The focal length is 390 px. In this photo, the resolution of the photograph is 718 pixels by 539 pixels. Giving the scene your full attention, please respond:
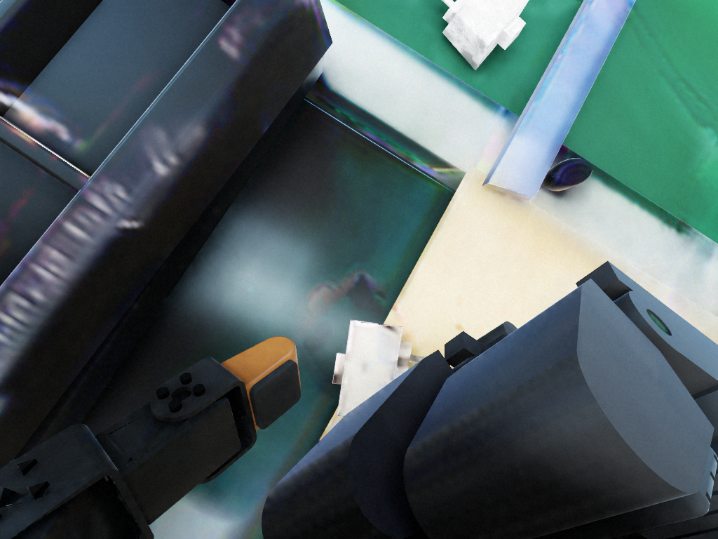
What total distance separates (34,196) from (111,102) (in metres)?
0.054

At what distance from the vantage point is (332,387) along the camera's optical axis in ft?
0.756

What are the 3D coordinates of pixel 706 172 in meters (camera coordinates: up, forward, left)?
(0.069, 0.277, -0.248)

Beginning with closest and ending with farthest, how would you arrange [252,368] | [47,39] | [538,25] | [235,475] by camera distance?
[252,368] < [47,39] < [235,475] < [538,25]

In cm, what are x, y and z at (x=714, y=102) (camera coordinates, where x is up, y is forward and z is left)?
(12.1, 28.3, -25.9)

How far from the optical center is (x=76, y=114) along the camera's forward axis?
0.177m

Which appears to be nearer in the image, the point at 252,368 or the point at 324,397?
the point at 252,368

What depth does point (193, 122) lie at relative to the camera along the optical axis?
0.164 meters

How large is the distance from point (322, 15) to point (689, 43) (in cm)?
27.9

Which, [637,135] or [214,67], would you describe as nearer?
[214,67]

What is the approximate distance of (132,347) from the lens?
214 millimetres

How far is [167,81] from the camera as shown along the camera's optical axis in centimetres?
18.3

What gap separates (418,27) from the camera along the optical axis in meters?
0.259

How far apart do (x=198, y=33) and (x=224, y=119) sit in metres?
0.052

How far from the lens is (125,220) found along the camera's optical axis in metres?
0.160

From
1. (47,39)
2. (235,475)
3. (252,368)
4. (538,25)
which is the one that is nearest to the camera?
(252,368)

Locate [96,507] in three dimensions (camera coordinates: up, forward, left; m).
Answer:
(-0.068, 0.111, 0.075)

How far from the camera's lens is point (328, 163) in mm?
241

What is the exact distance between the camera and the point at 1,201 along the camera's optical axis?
0.171 m

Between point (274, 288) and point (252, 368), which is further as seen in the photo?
point (274, 288)

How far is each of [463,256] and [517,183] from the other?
54 millimetres

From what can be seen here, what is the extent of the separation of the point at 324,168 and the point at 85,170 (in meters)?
0.122

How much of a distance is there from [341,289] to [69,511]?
0.157 metres
